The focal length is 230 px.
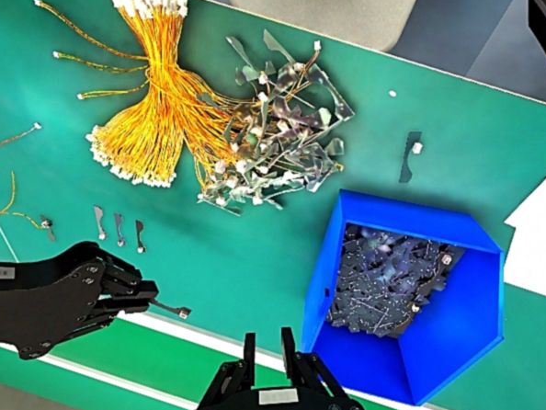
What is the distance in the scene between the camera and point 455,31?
29.14 inches

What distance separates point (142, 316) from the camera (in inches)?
16.82

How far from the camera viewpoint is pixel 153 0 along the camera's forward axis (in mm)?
152

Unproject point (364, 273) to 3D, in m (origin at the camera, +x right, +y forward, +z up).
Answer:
(0.093, 0.233, -0.069)

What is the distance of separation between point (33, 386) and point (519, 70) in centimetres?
205.1

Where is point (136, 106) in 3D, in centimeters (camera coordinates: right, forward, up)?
(-12.4, 21.5, 9.1)

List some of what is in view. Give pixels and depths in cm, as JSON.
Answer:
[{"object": "flat gray-brown strip", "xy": [177, 311], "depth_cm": 24.1}, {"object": "blue bin", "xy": [364, 315], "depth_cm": 26.9}, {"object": "flat dark gray strip", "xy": [405, 171], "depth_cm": 20.4}]

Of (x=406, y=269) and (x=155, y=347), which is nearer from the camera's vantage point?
(x=406, y=269)

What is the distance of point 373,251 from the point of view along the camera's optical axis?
0.215 m

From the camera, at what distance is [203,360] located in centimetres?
49.4

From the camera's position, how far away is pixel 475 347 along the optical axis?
0.578ft

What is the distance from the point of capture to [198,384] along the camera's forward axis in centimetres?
56.9

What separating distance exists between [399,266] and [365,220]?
0.242 feet

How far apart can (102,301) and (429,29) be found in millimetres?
1094

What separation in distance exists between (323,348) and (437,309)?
0.427 ft

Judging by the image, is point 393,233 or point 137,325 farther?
point 137,325

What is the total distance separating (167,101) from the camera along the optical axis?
199mm
